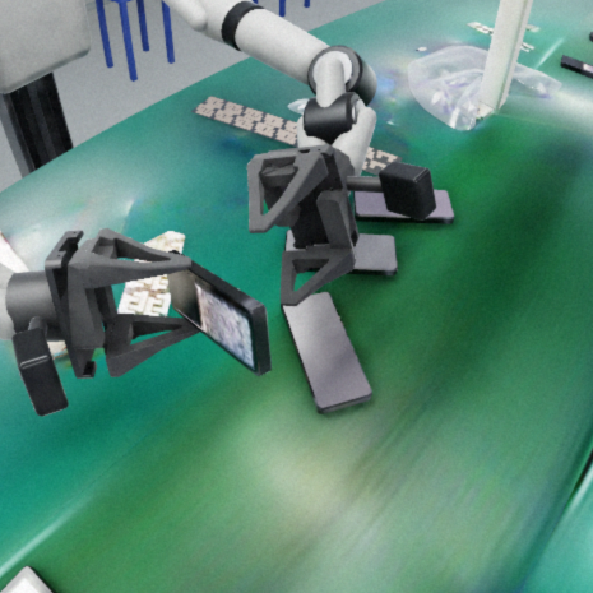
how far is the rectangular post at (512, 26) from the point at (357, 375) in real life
approximately 574 millimeters
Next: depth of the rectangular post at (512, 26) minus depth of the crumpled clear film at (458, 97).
approximately -111 millimeters
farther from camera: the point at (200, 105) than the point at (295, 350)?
yes
